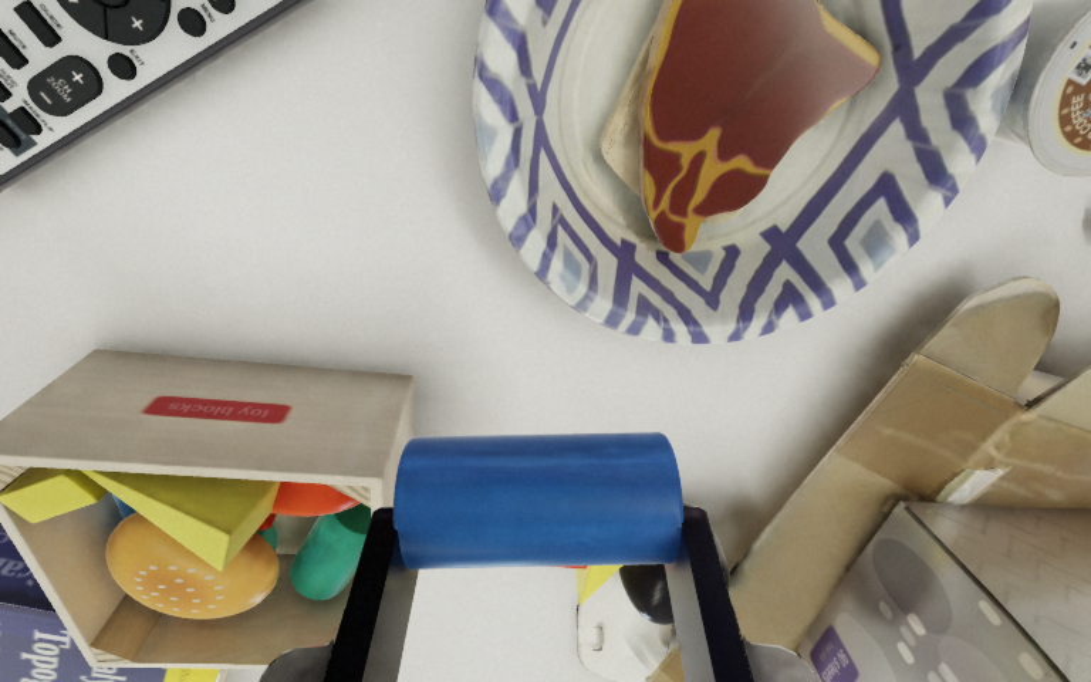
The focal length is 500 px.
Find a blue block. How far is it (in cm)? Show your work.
Location: (519, 526)
Edges: (393, 503), (681, 497)
Size in pixels = sqrt((681 - 393)**2 + (503 - 497)**2) = 288 px
Physical size ~ 5.9 cm
Distance from the camera = focal length * physical size / size in pixels = 500 * 5.9 / 288 = 10.2 cm
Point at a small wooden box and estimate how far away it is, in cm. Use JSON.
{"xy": [358, 452], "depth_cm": 18.0}
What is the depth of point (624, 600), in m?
0.317
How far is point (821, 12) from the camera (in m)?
0.142
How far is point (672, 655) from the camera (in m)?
0.299
